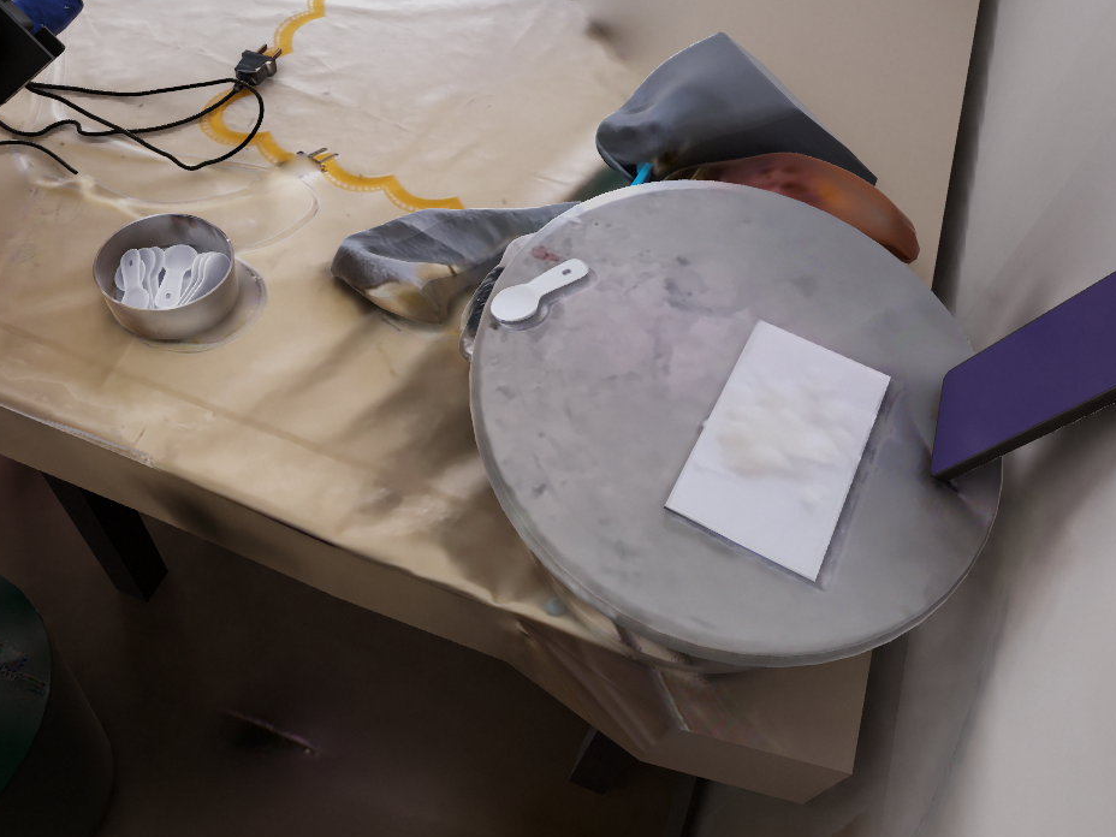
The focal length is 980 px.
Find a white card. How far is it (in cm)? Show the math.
Pixel: (777, 408)
Edge pixels: (713, 410), (852, 480)
Apparent size = √((852 - 713)² + (480 - 410)²) = 156 px
Physical size ≈ 9.1 cm
Distance from the camera = focal length × physical size / apparent size = 980 × 9.1 / 156 = 57.2 cm
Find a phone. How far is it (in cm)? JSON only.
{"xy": [1104, 343], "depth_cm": 50.7}
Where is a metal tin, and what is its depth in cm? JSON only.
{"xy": [112, 251], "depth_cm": 74.9}
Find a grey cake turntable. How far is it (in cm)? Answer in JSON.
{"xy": [586, 392], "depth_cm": 59.1}
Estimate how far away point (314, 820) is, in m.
1.250
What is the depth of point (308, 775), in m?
1.280
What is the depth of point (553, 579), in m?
0.657
